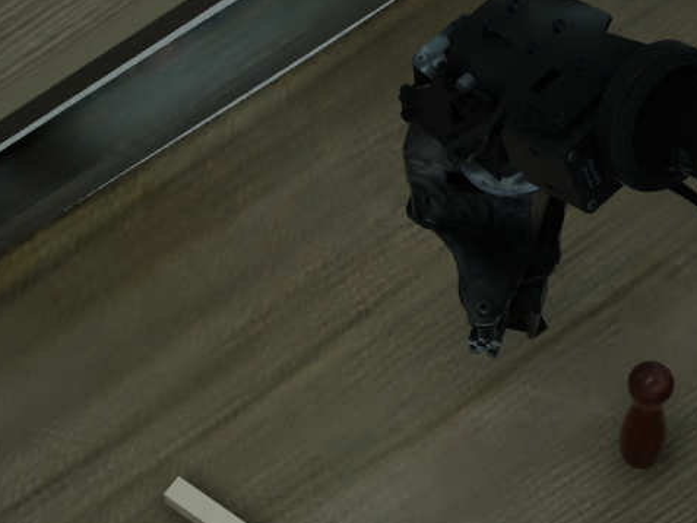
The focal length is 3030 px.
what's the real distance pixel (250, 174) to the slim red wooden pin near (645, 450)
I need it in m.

0.21 m

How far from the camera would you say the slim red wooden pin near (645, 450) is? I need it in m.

1.20 m

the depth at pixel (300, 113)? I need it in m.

1.30 m

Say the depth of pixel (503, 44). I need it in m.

1.01 m

